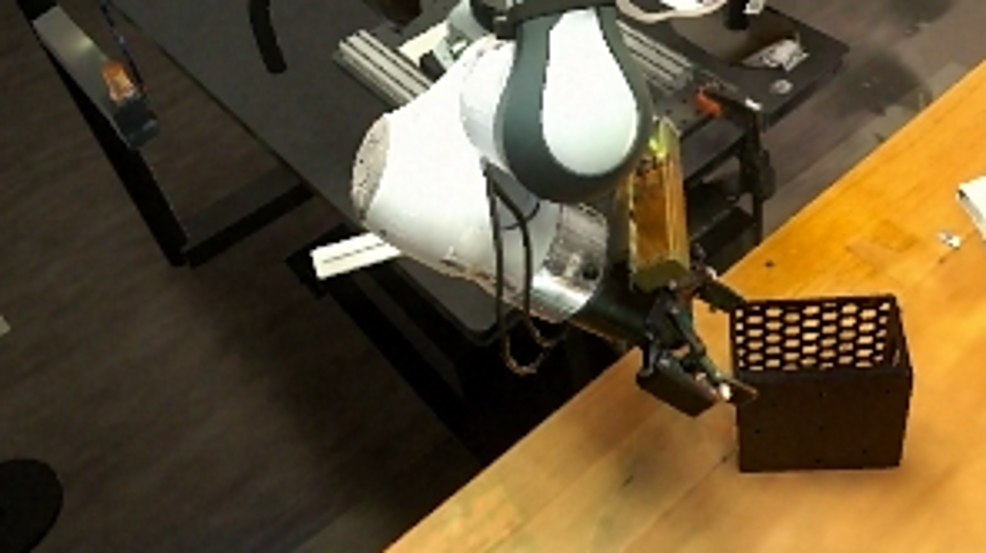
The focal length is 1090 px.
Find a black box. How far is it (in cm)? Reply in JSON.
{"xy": [837, 401], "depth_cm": 84.5}
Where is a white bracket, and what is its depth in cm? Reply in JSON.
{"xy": [374, 251], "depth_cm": 118.4}
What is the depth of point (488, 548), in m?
0.904
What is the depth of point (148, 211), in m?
1.212
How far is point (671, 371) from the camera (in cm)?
78.0
